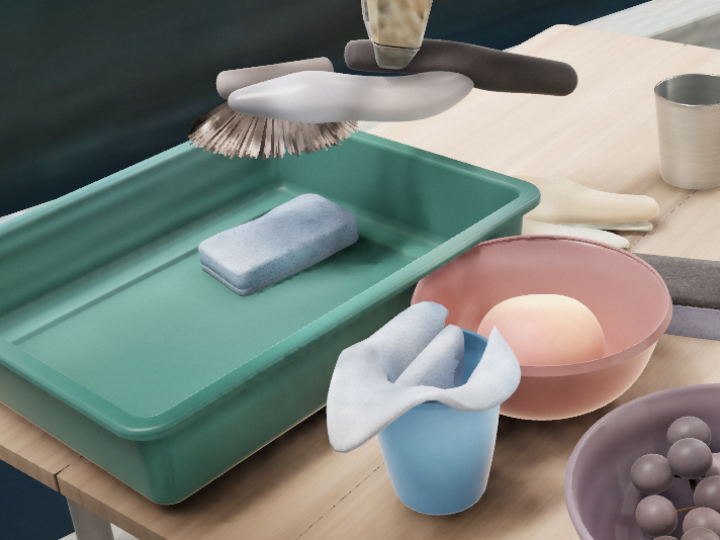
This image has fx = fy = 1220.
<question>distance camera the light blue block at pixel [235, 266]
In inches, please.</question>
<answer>Roughly 33.0 inches.</answer>
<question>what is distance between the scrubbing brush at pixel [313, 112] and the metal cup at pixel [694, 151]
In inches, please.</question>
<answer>The distance is about 12.0 inches.</answer>
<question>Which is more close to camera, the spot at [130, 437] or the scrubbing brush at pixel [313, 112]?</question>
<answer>The spot at [130, 437] is nearer the lens.</answer>
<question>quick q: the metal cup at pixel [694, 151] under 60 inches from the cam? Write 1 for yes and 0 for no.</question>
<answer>1</answer>
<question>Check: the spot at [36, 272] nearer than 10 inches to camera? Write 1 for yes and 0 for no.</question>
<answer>0</answer>
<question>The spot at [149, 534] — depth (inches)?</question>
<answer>Estimated at 25.5 inches.</answer>
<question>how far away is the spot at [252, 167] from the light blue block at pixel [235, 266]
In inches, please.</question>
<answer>I'd say 5.6 inches.</answer>
